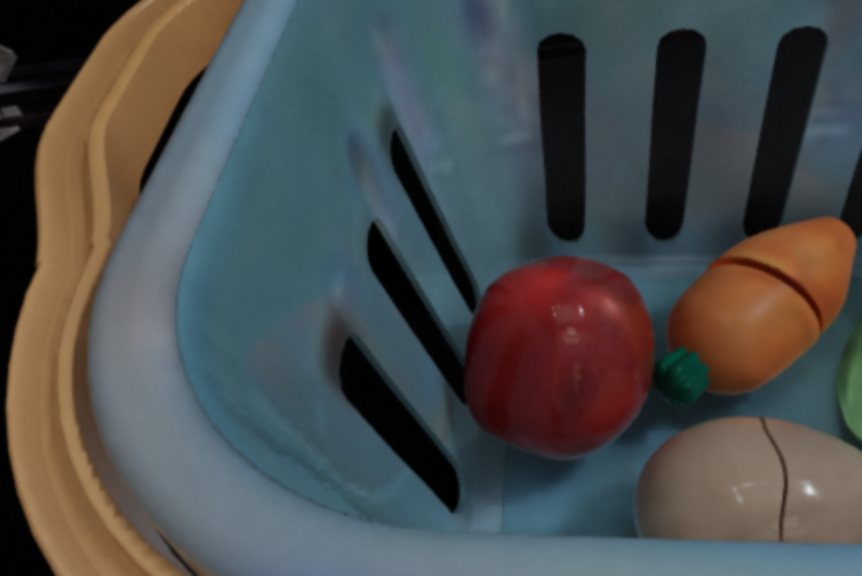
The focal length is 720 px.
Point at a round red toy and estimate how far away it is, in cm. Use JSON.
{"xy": [554, 340], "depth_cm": 17.2}
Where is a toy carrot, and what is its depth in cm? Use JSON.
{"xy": [719, 329], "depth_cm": 19.4}
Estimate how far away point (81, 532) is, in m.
0.080
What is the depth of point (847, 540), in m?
0.152
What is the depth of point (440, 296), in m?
0.198
